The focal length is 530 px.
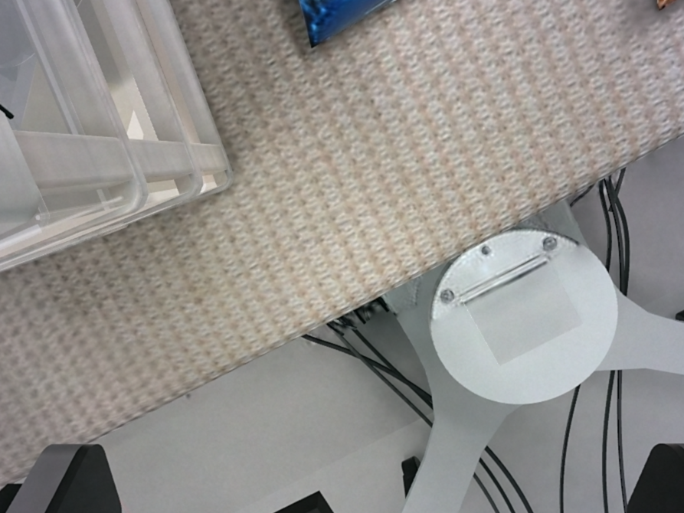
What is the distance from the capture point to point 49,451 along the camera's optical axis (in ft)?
0.248

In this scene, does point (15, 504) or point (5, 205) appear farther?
point (5, 205)

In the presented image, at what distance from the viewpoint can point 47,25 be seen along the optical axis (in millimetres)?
163

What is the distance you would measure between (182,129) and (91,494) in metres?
0.184

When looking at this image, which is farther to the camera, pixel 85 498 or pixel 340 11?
pixel 340 11

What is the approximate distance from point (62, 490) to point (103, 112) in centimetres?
13.0

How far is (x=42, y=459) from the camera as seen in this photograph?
0.243 feet

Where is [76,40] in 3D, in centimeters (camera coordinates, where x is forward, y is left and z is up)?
(16.4, 8.2, 6.7)

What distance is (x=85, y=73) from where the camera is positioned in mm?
166

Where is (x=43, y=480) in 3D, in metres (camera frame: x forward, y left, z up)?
(0.071, 0.041, -0.031)

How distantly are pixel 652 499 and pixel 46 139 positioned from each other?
0.145 metres

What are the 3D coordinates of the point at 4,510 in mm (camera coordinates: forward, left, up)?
(71, 47, -35)

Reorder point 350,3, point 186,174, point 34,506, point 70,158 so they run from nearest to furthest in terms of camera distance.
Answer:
point 34,506, point 70,158, point 186,174, point 350,3

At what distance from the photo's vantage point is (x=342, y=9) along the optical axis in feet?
0.843

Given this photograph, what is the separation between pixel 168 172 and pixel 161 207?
38 mm

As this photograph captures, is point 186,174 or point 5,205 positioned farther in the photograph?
point 186,174

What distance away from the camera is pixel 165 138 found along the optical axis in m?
0.230

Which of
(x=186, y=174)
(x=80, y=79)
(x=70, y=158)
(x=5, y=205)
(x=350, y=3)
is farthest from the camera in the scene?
(x=350, y=3)

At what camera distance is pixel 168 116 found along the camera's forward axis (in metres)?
0.228

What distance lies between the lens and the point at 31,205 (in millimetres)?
115

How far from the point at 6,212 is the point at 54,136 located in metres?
0.032

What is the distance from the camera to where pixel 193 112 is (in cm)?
28.8
